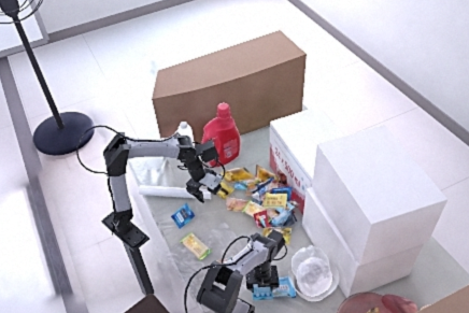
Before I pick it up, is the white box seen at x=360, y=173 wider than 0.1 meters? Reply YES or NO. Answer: YES.
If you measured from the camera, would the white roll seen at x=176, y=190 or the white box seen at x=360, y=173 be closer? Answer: The white box.
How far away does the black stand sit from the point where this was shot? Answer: Approximately 2.98 meters.
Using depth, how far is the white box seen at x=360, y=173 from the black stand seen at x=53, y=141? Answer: Approximately 2.16 meters.
